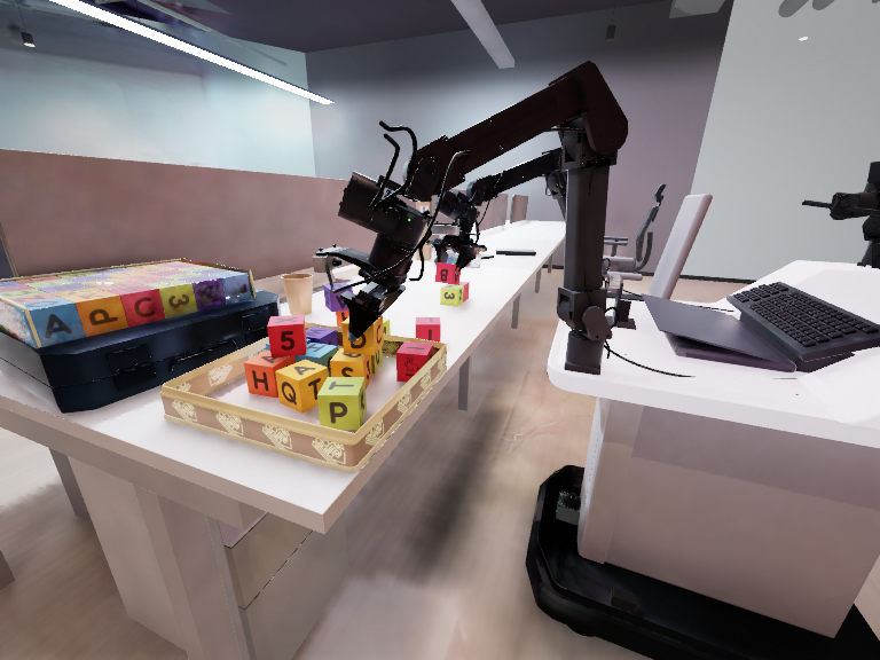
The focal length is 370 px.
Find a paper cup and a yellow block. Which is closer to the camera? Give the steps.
Paper cup: at (295, 282), depth ≈ 88.7 cm
Yellow block: at (311, 378), depth ≈ 50.6 cm
Comparison: 50.6 < 88.7
Answer: yellow block
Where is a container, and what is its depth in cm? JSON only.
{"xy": [306, 438], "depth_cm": 40.6}
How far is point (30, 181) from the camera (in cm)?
62.6
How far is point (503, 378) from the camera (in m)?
2.262
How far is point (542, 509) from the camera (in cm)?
114.7
